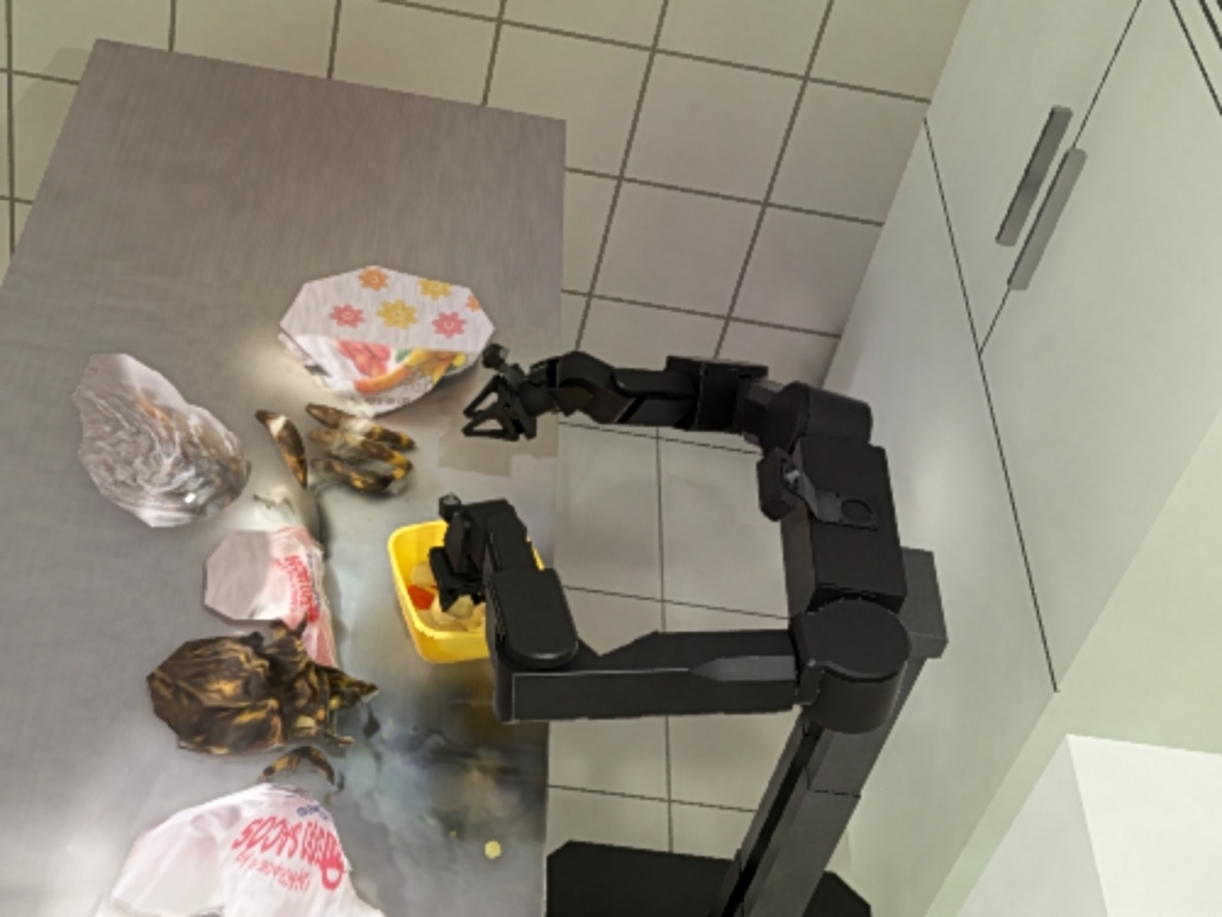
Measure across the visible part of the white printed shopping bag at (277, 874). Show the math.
Actual size ≈ 30.2 cm
Edges: (151, 826), (385, 916)
Size in the image = √((385 − 151)² + (916 − 826)²) = 251 px
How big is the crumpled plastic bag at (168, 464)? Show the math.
Actual size ≈ 28.9 cm
Edges: (76, 391), (224, 508)
Size in the image = √((224 − 76)² + (508 − 391)²) = 189 px
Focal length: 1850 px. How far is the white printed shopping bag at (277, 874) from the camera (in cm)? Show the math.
Distance from the camera = focal length × actual size / size in the image = 1850 × 30.2 / 251 = 222.6 cm
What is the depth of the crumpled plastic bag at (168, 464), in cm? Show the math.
Distance from the camera = focal length × actual size / size in the image = 1850 × 28.9 / 189 = 282.9 cm
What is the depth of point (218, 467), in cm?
264.1
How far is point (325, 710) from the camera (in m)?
2.384
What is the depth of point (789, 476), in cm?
220.6
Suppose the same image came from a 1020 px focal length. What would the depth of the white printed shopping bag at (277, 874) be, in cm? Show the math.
Distance from the camera = focal length × actual size / size in the image = 1020 × 30.2 / 251 = 122.7 cm
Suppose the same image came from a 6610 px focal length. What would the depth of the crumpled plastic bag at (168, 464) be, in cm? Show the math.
Distance from the camera = focal length × actual size / size in the image = 6610 × 28.9 / 189 = 1010.7 cm
